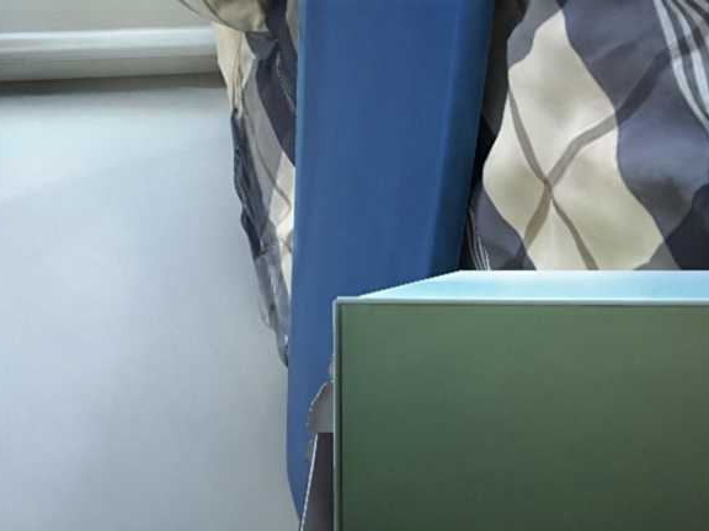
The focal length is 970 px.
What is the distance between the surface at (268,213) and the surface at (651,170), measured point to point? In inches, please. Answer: About 35 in
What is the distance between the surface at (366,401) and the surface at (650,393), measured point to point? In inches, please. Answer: About 1 in
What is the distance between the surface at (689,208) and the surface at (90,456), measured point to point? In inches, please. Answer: About 43 in
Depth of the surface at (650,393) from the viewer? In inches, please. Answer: About 4 in
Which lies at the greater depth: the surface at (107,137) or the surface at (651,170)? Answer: The surface at (107,137)
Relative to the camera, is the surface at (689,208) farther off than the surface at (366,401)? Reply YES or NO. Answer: YES
